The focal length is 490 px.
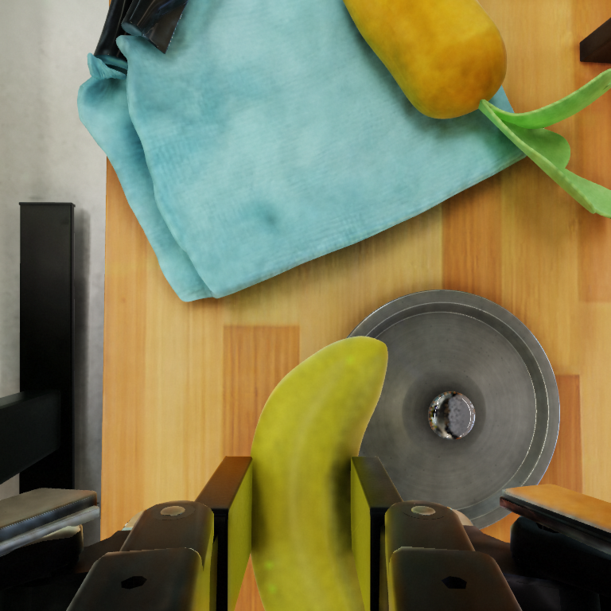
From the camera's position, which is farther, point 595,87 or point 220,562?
point 595,87

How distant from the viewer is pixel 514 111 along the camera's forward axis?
211mm

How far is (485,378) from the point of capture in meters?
0.201

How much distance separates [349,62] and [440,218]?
0.238 ft

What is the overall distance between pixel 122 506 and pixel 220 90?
0.542 ft

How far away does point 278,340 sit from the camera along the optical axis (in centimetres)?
19.8

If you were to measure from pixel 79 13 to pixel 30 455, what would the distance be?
65.7cm

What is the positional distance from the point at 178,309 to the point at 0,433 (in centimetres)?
45.5

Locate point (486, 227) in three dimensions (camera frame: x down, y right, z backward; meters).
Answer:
(-0.033, 0.076, -0.208)

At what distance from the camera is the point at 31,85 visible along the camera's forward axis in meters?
0.751

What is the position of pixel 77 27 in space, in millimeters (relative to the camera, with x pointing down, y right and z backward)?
(-431, -353, -762)

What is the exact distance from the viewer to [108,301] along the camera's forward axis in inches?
7.57

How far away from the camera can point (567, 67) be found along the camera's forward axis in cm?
21.4

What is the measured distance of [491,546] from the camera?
77 mm

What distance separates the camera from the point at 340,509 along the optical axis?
0.117 m

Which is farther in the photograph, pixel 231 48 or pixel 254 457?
pixel 231 48

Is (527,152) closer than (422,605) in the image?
No
